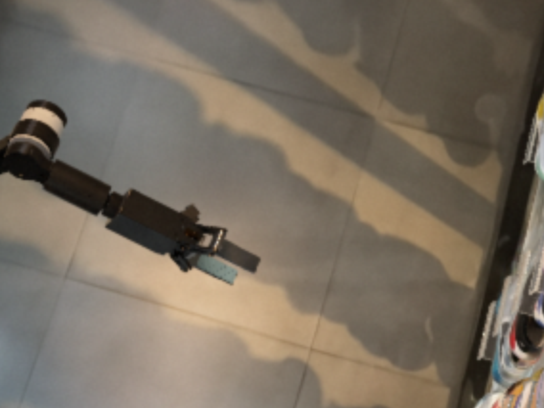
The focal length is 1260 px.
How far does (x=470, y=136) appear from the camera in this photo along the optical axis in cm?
310.5

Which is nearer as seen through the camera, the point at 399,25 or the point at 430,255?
the point at 430,255

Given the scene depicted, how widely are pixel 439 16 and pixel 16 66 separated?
1080 millimetres

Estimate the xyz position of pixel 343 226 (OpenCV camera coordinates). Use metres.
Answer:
(0.172, 0.055, 3.017)

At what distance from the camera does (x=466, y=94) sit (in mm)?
3144

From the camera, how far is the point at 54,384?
2869 millimetres

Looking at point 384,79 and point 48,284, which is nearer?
point 48,284

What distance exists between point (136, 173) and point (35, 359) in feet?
1.675

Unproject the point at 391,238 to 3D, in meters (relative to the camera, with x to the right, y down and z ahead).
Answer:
(0.286, 0.082, 3.010)

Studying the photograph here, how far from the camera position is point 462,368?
2.906 meters

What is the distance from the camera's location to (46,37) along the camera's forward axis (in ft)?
10.402

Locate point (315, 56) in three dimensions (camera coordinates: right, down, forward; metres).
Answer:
(0.108, -0.371, 3.170)

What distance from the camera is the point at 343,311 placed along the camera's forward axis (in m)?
2.946

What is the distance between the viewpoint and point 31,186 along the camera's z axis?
303.2 cm

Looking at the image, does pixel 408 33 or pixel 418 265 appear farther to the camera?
pixel 408 33

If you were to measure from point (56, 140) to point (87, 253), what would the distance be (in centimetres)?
128.1

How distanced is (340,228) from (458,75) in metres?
0.510

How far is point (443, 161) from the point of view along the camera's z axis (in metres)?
3.081

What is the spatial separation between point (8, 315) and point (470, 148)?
1.183 meters

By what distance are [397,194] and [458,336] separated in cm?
37.4

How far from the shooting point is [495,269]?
2.990 metres
